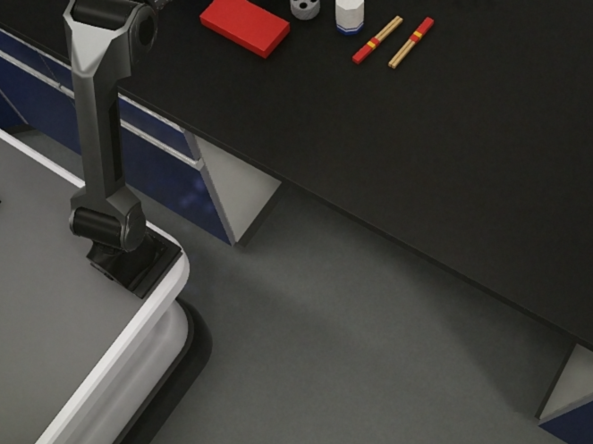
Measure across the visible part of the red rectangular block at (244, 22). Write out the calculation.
True size ≈ 8.4 cm
Opposite edges: (234, 41), (254, 4)
Size in the image = √((254 − 234)² + (41 − 4)²) = 42 px
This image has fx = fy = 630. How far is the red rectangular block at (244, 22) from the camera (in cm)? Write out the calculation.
Distance = focal length × true size / size in the image = 630 × 8.4 / 42 = 126.0 cm
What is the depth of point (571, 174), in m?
1.056
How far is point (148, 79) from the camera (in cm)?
117.8
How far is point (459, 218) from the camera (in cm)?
103.7
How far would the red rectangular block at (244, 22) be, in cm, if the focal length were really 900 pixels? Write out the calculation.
Distance = focal length × true size / size in the image = 900 × 8.4 / 42 = 180.0 cm
